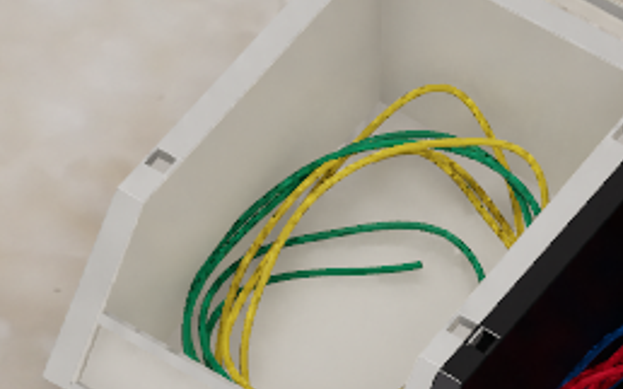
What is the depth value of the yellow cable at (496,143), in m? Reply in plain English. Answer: It's 1.68 metres away.
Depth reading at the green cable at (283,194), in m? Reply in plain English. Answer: 1.69 metres or so.
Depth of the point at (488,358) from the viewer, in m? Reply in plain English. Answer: Roughly 1.58 metres.
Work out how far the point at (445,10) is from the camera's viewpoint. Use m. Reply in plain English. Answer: Approximately 1.68 metres.
